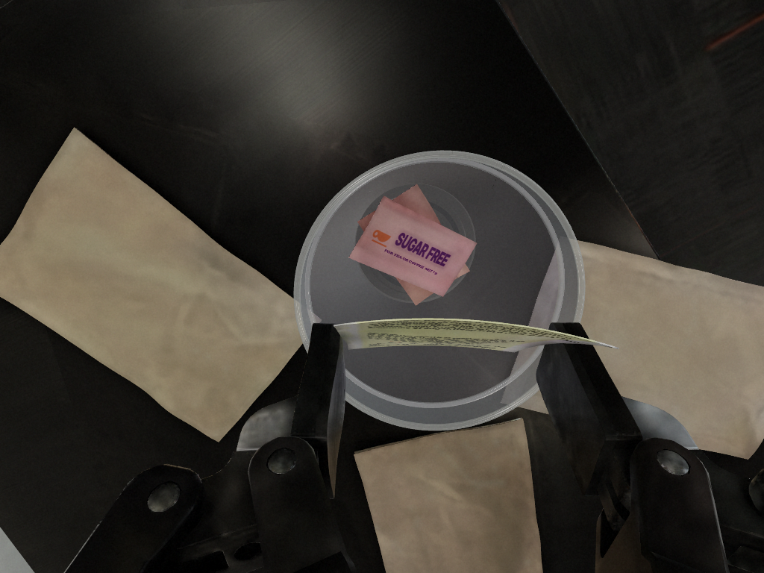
**Question:** Width of the pink packet near (430,265) please. Give it in centimetres.
**Answer:** 3.5 centimetres

**Question:** what depth is the yellow packet near (485,339) at
Give it in centimetres.
**Answer:** 10.7 centimetres

